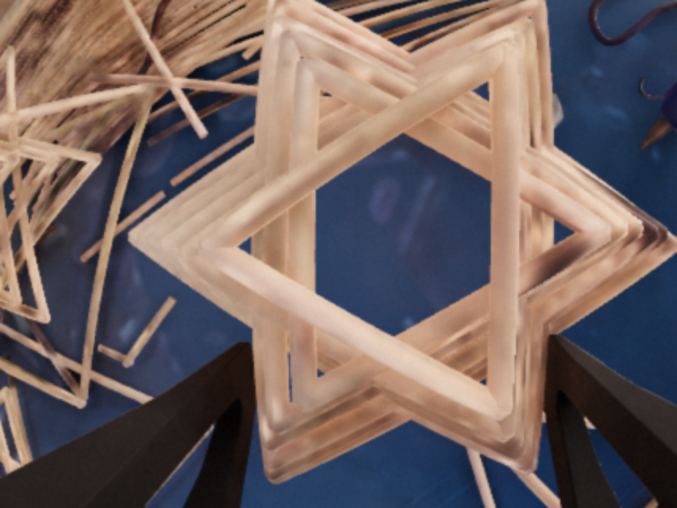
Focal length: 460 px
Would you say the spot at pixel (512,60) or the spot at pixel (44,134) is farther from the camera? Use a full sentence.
Seen from the camera, of the spot at pixel (512,60) and the spot at pixel (44,134) the further one is the spot at pixel (44,134).
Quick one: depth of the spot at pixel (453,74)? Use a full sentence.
Measured from the camera, the spot at pixel (453,74) is 6.6cm away.
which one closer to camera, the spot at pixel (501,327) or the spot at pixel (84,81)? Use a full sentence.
Of the spot at pixel (84,81) and the spot at pixel (501,327), the one nearer the lens is the spot at pixel (501,327).
